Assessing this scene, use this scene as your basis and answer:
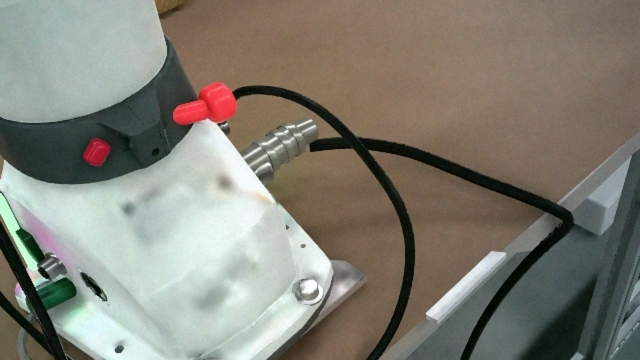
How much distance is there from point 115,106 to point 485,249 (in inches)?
10.35

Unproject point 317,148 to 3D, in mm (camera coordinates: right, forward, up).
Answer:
(-2, 489, 23)

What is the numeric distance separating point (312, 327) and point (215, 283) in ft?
0.273

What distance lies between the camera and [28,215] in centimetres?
40.1

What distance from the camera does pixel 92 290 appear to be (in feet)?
1.362

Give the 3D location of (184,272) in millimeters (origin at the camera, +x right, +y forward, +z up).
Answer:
(-75, 371, -51)

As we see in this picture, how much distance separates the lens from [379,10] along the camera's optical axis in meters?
0.735

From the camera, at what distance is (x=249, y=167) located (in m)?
0.427

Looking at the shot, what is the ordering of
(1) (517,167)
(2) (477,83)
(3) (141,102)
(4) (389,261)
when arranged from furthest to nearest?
(2) (477,83) → (1) (517,167) → (4) (389,261) → (3) (141,102)

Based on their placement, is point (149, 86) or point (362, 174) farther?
point (362, 174)

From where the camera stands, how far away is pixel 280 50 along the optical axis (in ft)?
2.267

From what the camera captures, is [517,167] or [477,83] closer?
[517,167]

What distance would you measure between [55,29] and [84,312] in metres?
0.188

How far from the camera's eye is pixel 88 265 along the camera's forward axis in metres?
0.385

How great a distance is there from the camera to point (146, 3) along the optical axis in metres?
0.366

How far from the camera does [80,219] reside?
1.233 ft

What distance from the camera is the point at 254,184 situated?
412 mm

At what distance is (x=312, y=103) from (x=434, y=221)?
0.502ft

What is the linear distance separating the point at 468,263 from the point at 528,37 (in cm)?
30.5

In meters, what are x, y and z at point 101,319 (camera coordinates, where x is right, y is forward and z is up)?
(-0.137, 0.422, -0.088)

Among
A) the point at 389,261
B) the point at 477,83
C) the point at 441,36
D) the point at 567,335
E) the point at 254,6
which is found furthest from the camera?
the point at 567,335

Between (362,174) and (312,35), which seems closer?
(362,174)

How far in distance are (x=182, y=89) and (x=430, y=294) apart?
206 millimetres
